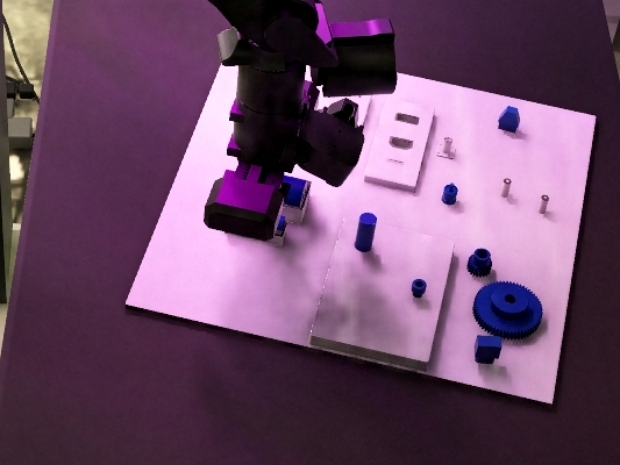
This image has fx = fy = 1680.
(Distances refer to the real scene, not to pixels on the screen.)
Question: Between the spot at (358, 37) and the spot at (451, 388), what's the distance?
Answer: 1.0 feet

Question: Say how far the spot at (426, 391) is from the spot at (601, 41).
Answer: 1.8 feet

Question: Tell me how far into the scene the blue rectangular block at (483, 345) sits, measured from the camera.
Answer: 4.8 feet

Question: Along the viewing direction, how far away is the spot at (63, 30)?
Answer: 5.7 feet

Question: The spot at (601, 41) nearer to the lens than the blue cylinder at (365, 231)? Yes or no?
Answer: no

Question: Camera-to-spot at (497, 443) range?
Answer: 4.7 feet

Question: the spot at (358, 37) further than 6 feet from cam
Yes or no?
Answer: no

